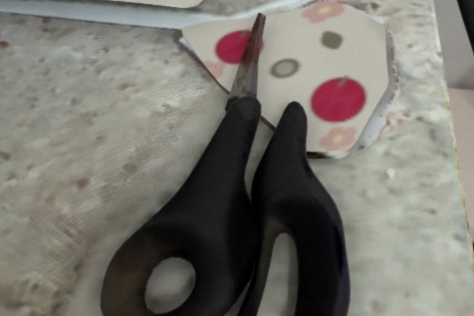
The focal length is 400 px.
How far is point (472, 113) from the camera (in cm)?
53.1
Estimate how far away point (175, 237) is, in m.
0.117
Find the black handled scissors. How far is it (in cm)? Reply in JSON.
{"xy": [212, 205], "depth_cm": 12.2}
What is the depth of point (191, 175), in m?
0.127
